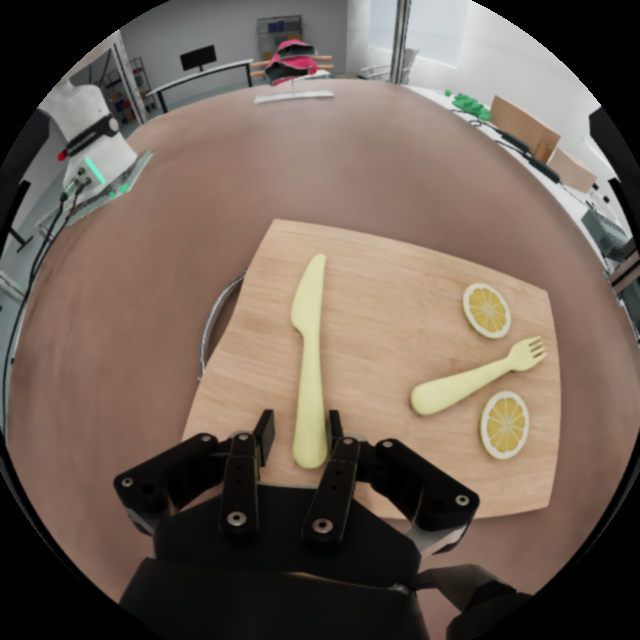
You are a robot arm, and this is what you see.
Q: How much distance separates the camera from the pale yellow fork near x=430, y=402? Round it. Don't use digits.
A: Fifteen centimetres.
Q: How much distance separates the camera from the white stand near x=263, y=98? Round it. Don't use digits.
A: Fifty-three centimetres.
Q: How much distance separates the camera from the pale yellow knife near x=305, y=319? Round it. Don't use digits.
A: Nineteen centimetres.
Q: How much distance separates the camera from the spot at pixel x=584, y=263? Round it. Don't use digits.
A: Twenty-five centimetres.
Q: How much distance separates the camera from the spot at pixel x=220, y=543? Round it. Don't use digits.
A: Five centimetres.
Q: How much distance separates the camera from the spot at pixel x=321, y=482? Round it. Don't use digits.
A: Seven centimetres.
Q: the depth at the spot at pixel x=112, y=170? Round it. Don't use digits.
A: Thirty-one centimetres.
